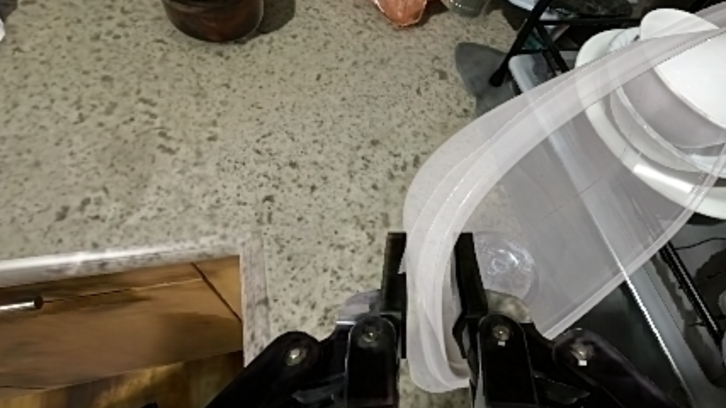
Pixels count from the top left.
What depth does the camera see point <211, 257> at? 32.1 cm
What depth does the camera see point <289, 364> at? 9.2 cm
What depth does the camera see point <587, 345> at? 8.4 cm
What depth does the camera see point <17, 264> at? 29.5 cm
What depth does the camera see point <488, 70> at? 44.2 cm
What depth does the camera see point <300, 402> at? 10.0 cm
